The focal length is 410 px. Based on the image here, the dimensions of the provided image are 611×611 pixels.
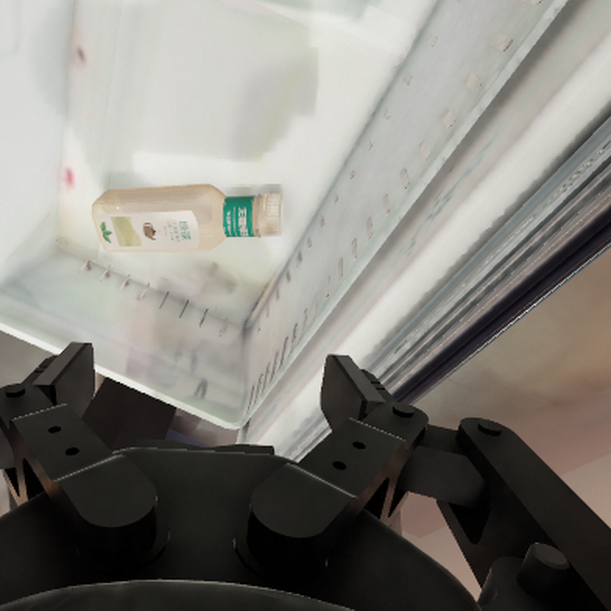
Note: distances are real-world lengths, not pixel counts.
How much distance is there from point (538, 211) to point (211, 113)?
0.966 ft

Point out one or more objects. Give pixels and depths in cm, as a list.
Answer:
- drink bottle (201,223): 39.6 cm

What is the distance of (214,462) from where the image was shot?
0.08 metres

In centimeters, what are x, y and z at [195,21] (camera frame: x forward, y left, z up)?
(35.3, 10.3, 23.5)

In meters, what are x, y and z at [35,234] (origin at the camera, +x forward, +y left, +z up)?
(0.420, 0.326, 0.083)

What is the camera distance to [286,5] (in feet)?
1.15

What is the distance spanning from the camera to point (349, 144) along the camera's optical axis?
0.41m

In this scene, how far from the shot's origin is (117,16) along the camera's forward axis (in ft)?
1.13

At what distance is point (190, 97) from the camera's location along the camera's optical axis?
38.5 centimetres

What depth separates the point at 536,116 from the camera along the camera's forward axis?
0.22 metres

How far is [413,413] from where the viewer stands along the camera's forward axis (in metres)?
0.11

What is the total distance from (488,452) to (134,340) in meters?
0.42

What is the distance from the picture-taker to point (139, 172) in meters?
0.42

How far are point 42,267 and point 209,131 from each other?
0.26 meters

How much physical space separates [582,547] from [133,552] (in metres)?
0.07
